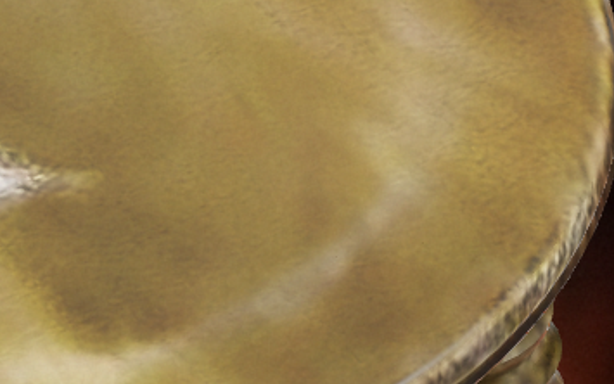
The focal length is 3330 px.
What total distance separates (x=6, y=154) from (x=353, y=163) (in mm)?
94

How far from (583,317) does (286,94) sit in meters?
0.663

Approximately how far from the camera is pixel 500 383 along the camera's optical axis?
0.958m

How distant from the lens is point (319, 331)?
0.848 m

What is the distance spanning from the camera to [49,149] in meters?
0.900

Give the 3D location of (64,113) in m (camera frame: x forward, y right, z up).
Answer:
(0.910, -0.066, 0.022)

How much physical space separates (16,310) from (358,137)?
111 millimetres

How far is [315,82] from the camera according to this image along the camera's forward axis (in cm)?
92.0

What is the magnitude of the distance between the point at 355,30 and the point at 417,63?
0.072ft

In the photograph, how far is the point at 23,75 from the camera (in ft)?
3.020

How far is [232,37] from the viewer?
36.74 inches

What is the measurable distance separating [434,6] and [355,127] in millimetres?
54

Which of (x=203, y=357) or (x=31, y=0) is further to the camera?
(x=31, y=0)

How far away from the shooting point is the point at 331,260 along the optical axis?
34.19 inches

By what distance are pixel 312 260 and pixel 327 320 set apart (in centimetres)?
2.5

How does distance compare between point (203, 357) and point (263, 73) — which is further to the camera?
point (263, 73)

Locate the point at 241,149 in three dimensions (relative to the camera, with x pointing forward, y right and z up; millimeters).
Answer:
(901, -18, 11)

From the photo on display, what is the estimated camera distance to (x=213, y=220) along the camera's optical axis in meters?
0.881

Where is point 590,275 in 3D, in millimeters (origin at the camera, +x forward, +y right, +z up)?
(1538, 131, -39)

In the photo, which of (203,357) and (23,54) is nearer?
(203,357)

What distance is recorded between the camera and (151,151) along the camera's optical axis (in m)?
0.900
